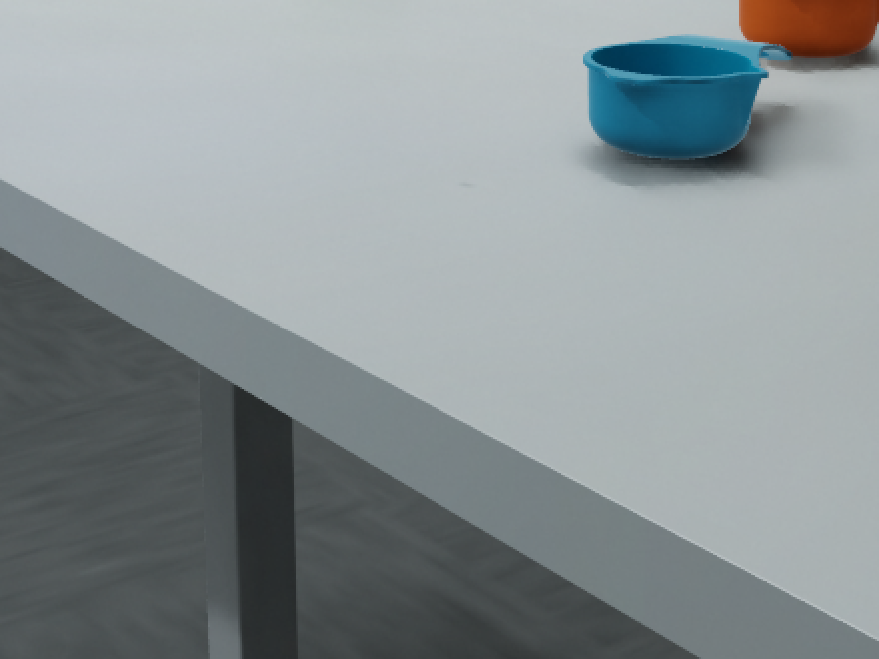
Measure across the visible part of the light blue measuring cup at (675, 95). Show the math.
True span ≈ 6.1 cm
Edge pixels: (587, 95), (756, 95)
Apparent span = 756 - 587 = 169 px
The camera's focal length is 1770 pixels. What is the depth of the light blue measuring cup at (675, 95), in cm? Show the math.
Depth = focal length · true span / apparent span = 1770 · 6.1 / 169 = 63.9 cm
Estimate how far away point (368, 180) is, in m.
0.60
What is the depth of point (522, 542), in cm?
40.0
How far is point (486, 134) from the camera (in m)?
0.67
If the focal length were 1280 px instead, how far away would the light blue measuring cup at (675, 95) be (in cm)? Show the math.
Depth = focal length · true span / apparent span = 1280 · 6.1 / 169 = 46.2 cm
